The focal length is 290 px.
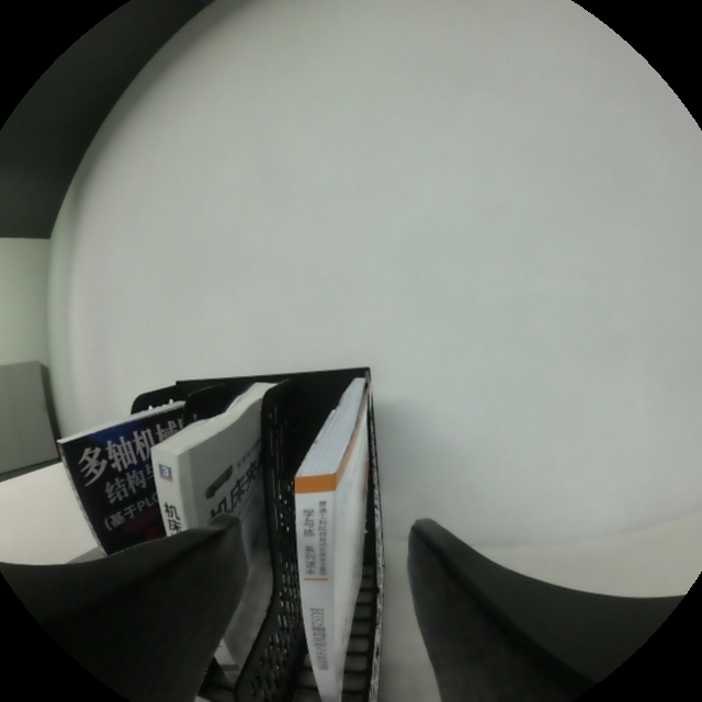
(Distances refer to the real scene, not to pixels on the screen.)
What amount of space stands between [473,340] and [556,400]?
0.398ft

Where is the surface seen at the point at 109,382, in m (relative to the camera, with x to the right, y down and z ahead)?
(-0.887, 0.115, 0.779)

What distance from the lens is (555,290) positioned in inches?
9.77

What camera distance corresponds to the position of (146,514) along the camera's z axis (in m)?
0.191

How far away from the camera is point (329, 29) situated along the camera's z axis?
0.310 m

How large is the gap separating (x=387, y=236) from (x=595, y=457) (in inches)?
14.68

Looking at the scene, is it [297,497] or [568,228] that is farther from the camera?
[568,228]

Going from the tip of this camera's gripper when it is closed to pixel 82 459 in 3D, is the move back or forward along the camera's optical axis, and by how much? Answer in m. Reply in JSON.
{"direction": "forward", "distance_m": 0.088}

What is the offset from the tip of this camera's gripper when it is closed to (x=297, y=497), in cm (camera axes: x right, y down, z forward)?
(-1.1, -0.4, 2.1)

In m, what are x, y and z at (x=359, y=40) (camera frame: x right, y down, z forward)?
(0.015, -0.560, 0.293)

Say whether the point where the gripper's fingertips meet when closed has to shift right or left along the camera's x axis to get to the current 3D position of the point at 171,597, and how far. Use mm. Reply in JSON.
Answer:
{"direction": "left", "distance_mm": 24}

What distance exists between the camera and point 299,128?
359 millimetres

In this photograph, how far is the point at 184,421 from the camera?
22.2cm

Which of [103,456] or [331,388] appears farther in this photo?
[331,388]

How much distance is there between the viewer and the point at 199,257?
473 mm

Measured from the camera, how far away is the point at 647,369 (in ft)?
0.658

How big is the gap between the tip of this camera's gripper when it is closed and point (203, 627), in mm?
37

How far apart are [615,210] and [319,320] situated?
407 mm

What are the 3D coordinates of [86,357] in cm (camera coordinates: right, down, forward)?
(-125.5, 2.9, 94.1)

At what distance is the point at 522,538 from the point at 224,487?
0.374 meters

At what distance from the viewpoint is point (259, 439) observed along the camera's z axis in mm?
211

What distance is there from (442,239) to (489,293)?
81 millimetres

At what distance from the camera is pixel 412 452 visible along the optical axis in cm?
33.5

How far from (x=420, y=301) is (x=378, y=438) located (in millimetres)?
178

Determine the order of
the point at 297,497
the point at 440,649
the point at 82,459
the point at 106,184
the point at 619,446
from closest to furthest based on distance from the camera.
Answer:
the point at 440,649, the point at 297,497, the point at 82,459, the point at 619,446, the point at 106,184

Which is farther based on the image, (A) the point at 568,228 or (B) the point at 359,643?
(A) the point at 568,228

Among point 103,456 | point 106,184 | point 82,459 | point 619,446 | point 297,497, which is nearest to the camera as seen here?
point 297,497
